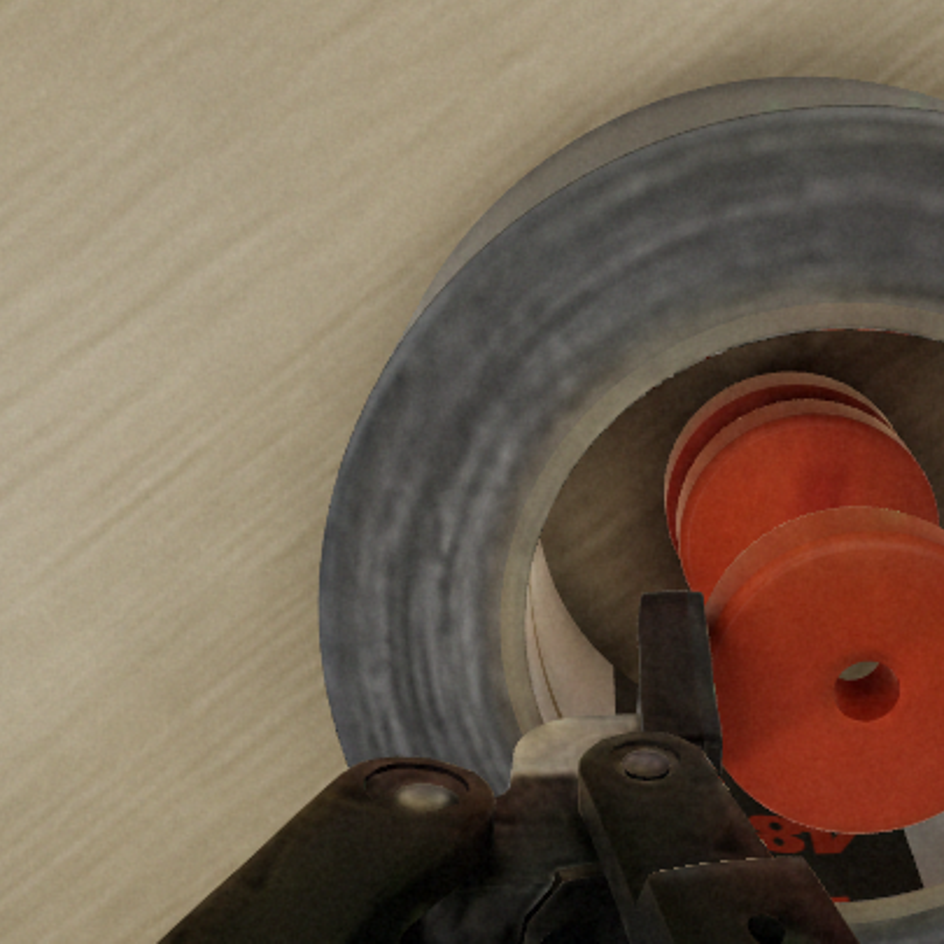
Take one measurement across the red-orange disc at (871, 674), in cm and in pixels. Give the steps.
Real size ≈ 3.7 cm
Endpoints: (851, 506), (890, 829)
Size in pixels = √((890 − 851)² + (829 − 506)²) = 325 px
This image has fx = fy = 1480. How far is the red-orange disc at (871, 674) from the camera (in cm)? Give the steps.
Distance from the camera = focal length × real size / size in pixels = 1480 × 3.7 / 325 = 16.8 cm
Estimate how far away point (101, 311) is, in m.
0.22
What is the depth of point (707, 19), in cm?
21.0
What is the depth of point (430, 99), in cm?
21.2
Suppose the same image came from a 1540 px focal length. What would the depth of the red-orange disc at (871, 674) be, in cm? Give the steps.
Distance from the camera = focal length × real size / size in pixels = 1540 × 3.7 / 325 = 17.5 cm
